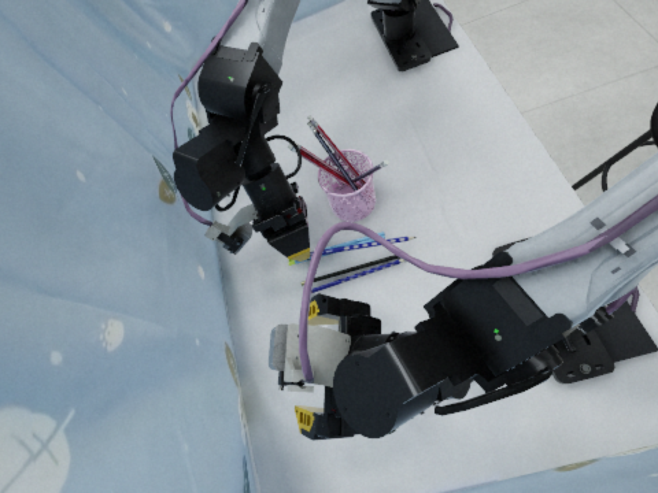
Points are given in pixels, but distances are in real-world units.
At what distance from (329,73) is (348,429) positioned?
0.709 m

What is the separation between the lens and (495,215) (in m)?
0.600

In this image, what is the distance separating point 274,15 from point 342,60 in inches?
17.95

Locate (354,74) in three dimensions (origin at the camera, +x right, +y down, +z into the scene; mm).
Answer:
(52, -367, 786)

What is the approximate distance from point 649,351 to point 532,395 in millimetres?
152

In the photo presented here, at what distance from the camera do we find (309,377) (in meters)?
0.297

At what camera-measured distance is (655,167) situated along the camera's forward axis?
21.5 cm

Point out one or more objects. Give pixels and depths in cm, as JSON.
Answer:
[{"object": "pink mesh pen holder", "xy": [337, 201], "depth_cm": 58.6}]

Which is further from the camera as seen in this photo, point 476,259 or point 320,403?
point 476,259

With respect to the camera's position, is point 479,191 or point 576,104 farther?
point 576,104

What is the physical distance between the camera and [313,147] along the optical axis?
72.9cm

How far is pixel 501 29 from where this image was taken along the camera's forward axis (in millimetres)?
1732

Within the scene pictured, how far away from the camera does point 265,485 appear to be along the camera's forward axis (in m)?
0.507

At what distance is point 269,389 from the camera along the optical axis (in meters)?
0.558

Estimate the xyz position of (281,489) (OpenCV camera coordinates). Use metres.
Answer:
(-0.066, 0.335, 0.501)

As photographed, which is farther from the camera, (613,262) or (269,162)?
(269,162)

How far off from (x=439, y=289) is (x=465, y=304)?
11.72 inches

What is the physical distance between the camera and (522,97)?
1560mm
